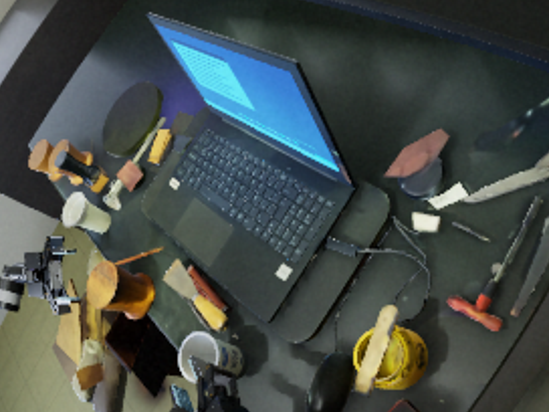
Q1. How far does the red handled scissors at [499, 188] lie from the point of view of this shot (m)?
A1. about 0.627 meters

Q2. depth of the round dark turntable at [132, 132]
(Unit: m)
A2. about 1.108 meters

Q3. The black laptop at [251, 144] vs the dark laptop stand at [303, 310]: is the first one nearer the camera?
A3. no

Q4. Check if the yellow jar at [410, 350] is closer to camera than the surface at [198, 140].
A4. yes

Q5. Estimate how far from the lens the surface at [59, 104] is. (Unit: m)
A5. about 1.427 meters

Q6. Work out how far the surface at [29, 124] is from the camera's viewpoint. (Unit: m)
A6. about 1.543 meters

Q7. Who's closer to the camera, the surface at [283, 312] or the surface at [469, 1]?
A7. the surface at [469, 1]

Q8. Tell me: the surface at [198, 368] or the surface at [507, 45], which is nearer the camera?
A8. the surface at [507, 45]

